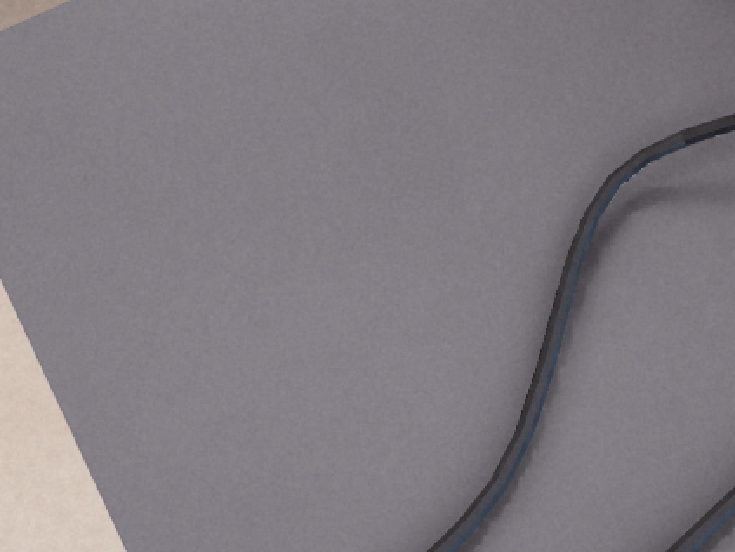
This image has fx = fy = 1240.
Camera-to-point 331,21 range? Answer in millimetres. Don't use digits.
three hundred eighty-eight millimetres
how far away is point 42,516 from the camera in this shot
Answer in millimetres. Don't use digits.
one thousand one hundred twenty-four millimetres
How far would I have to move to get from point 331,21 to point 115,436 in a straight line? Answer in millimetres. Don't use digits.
one hundred fifty-six millimetres
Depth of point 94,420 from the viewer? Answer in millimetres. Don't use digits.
three hundred four millimetres
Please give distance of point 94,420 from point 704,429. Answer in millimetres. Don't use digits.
one hundred forty-six millimetres
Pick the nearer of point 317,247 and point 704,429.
point 704,429
